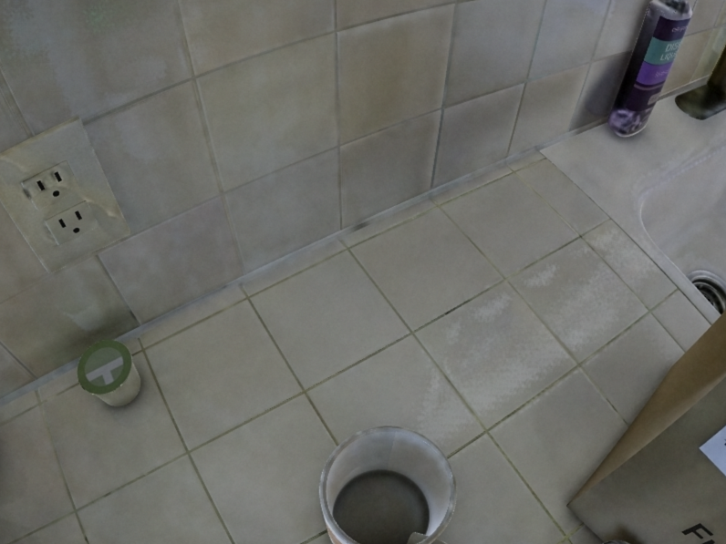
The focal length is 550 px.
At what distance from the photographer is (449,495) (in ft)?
1.018

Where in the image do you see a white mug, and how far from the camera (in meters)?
[393,493], 0.393 meters

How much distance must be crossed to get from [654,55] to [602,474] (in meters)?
0.485

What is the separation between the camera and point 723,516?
0.844 feet

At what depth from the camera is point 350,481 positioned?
1.297ft

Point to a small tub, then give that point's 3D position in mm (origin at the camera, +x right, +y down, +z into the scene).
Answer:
[117, 383], at (-199, 88, 406)

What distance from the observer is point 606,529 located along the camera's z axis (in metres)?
0.361

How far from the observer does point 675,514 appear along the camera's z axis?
11.49 inches

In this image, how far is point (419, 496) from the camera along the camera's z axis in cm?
39.1

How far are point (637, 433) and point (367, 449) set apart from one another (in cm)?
22.0

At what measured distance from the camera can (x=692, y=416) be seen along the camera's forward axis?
0.254 metres

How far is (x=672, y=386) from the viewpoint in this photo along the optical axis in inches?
15.76

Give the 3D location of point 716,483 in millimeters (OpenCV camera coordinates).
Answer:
(206, 118, 254)

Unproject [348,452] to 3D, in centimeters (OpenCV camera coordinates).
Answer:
(-0.9, 11.6, 33.7)
